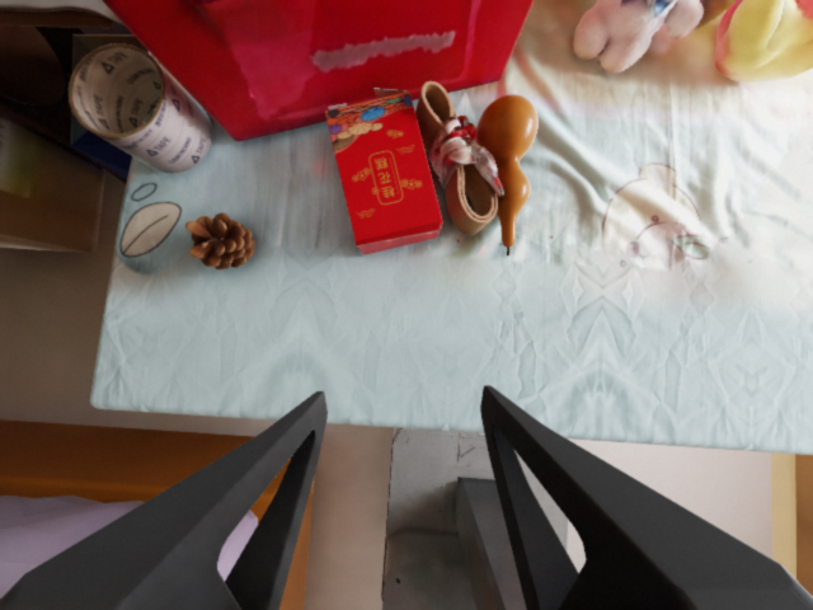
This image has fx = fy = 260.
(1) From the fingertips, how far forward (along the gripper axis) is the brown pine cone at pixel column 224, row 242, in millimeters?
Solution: 147 millimeters
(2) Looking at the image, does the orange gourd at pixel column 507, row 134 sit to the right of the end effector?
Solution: yes
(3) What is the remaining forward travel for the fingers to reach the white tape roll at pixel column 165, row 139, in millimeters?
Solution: 178 millimeters
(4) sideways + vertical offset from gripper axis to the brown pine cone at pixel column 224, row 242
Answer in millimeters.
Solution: left 160 millimeters / up 38 millimeters
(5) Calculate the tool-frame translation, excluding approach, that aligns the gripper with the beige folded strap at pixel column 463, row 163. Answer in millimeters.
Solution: right 47 millimeters / up 100 millimeters
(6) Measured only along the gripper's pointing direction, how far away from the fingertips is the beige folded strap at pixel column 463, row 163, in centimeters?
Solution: 15.9 centimeters
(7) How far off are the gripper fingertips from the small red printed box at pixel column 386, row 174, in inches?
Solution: 7.3 inches
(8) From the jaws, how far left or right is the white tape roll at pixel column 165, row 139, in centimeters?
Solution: left 20.7 centimeters
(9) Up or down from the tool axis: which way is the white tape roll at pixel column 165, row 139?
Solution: up
